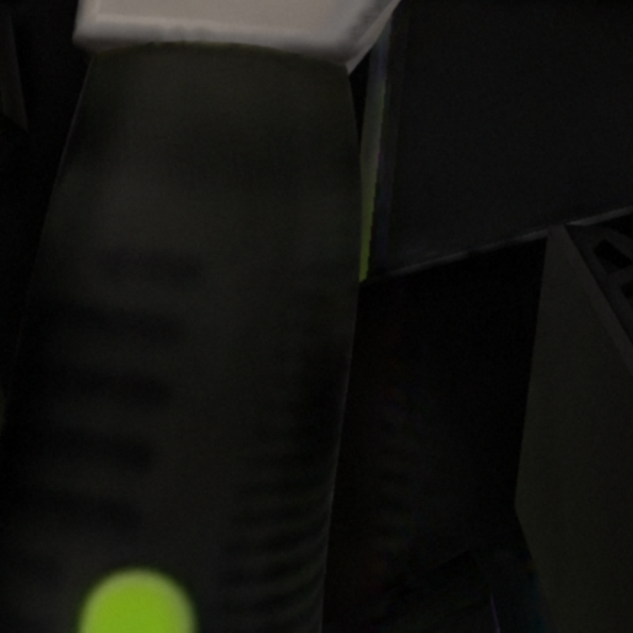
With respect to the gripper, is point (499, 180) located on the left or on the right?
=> right
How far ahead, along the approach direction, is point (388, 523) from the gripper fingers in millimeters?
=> 12 mm
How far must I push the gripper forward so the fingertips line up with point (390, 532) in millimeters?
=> 12 mm
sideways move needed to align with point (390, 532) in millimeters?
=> 15 mm right
